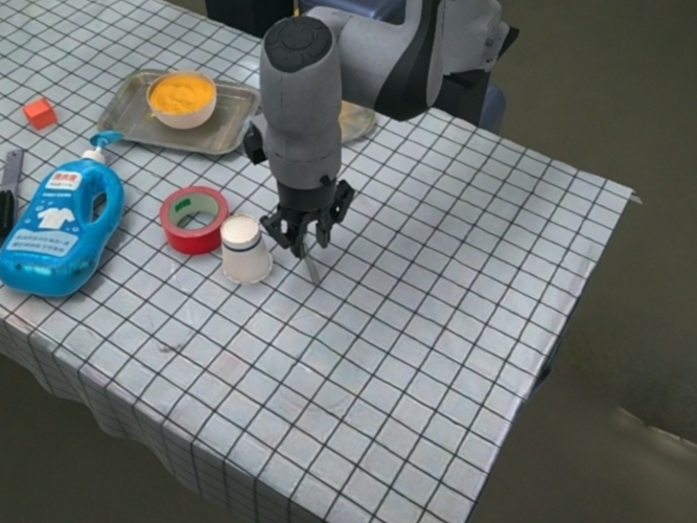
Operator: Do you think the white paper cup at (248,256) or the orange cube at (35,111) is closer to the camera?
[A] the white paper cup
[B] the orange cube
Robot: [A] the white paper cup
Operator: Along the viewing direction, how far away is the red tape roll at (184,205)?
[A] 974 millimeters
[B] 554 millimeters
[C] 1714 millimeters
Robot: [A] 974 millimeters
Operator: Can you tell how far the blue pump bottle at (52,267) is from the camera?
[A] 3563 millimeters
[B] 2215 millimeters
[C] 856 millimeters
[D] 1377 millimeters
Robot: [C] 856 millimeters
